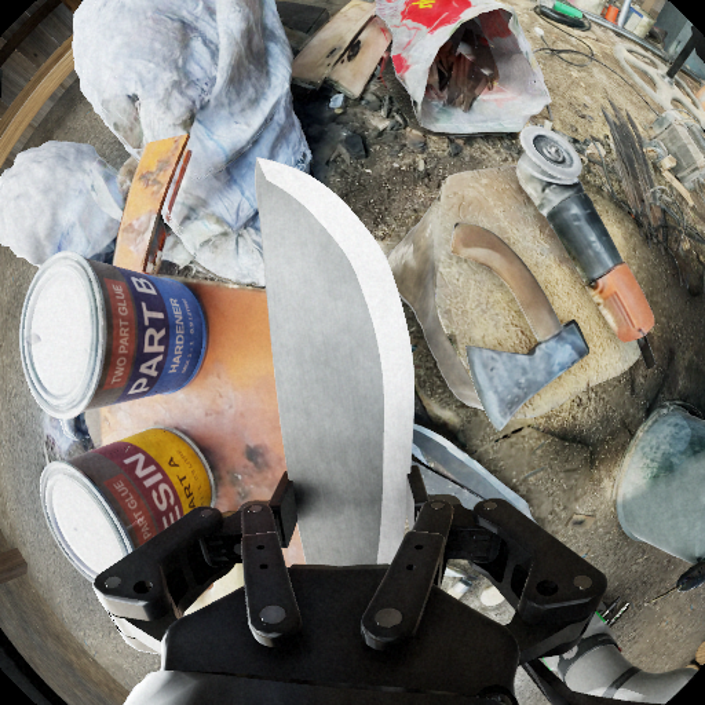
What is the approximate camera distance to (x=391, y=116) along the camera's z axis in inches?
21.46

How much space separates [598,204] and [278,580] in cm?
76.2

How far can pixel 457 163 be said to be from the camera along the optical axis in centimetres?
52.2

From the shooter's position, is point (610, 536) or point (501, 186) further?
point (610, 536)

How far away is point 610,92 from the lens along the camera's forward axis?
50.4 cm

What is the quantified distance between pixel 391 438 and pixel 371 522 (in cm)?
4.4

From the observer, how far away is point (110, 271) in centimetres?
15.1

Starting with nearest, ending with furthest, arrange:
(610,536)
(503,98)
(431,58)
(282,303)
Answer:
(282,303)
(431,58)
(610,536)
(503,98)

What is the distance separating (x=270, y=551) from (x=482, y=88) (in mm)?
796

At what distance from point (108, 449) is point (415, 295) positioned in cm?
41.4

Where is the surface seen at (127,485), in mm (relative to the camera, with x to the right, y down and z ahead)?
(-140, 83, 157)

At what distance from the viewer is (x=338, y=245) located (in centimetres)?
13.1

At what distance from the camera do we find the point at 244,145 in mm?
335

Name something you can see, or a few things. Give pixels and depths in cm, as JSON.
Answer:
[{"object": "grey machete blade", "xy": [342, 347], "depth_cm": 13.4}, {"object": "long narrow strip", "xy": [639, 194], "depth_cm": 46.2}, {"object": "blue can", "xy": [134, 357], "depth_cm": 16.0}]

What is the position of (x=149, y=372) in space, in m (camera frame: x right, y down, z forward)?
(-0.129, 0.013, 0.179)

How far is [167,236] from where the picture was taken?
1.938 feet

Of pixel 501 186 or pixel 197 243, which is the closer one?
pixel 501 186

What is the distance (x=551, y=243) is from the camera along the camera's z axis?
0.33 metres
